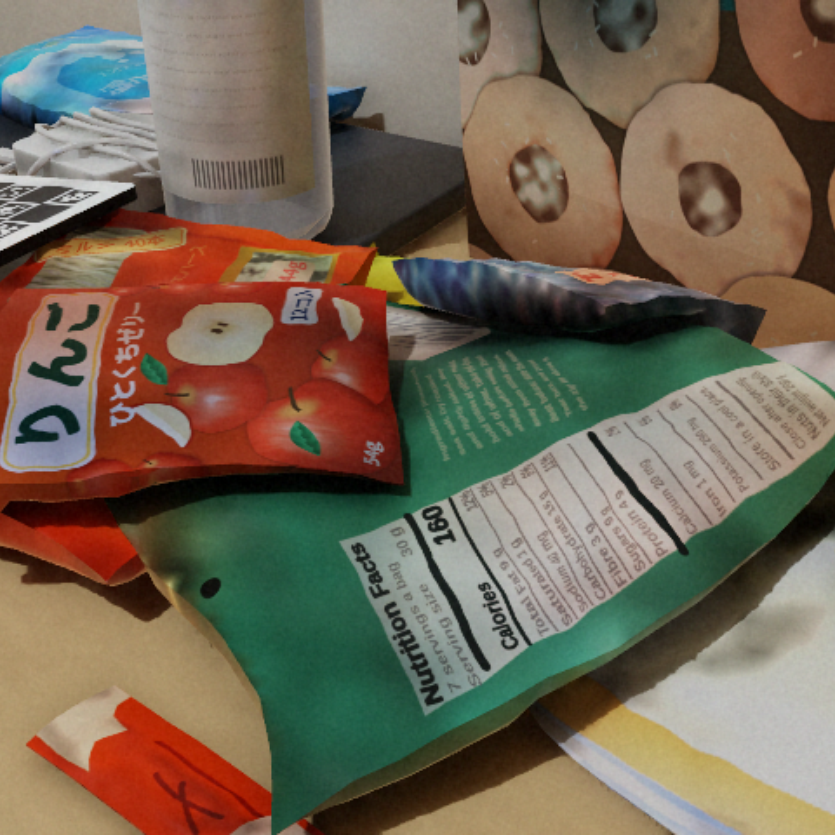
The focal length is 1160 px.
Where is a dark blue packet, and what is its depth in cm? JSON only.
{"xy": [494, 291], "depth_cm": 40.3}
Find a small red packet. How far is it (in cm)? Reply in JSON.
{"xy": [140, 743], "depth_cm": 30.3}
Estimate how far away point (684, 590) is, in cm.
30.5
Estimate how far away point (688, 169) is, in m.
0.436
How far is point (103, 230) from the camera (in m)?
0.485
